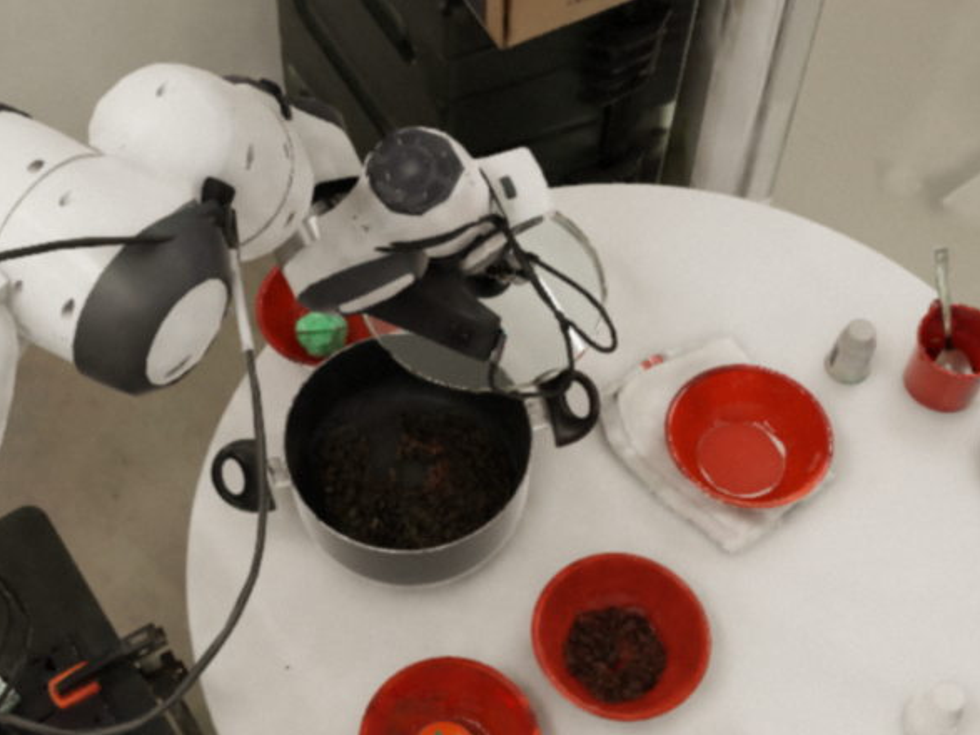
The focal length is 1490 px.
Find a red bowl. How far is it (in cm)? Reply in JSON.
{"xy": [733, 456], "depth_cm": 152.6}
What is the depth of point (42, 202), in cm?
80.1
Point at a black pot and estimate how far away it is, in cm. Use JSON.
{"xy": [339, 400], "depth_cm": 157.2}
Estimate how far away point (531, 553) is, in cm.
148.8
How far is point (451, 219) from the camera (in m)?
1.150
